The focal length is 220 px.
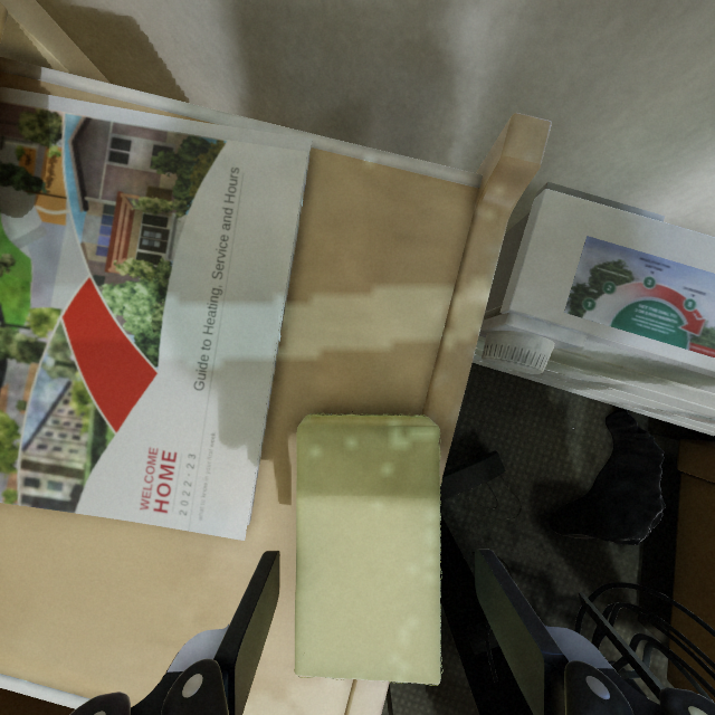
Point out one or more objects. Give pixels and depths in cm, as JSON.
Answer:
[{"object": "dark crumpled cloth", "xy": [628, 493], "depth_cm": 75.8}]

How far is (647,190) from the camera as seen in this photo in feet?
0.641

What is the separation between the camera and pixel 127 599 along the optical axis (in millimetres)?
127

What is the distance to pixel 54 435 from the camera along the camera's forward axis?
123mm

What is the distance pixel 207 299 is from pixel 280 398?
0.068 m

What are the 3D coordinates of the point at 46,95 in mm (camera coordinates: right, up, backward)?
(-173, 146, -124)

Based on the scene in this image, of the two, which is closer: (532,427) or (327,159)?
(327,159)

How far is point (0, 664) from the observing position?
12.8 centimetres

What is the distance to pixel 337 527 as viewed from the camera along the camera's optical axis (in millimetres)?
101

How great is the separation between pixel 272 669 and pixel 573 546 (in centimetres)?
121.1

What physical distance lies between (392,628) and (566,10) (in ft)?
1.072

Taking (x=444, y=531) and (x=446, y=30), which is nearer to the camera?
(x=446, y=30)

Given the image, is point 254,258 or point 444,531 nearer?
point 254,258

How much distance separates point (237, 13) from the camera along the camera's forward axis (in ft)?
0.537

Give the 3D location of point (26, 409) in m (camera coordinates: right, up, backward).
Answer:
(-0.181, -0.028, -0.122)

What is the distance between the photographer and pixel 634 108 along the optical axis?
0.150 m

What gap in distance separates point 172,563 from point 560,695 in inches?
6.87

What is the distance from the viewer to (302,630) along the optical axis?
0.102m
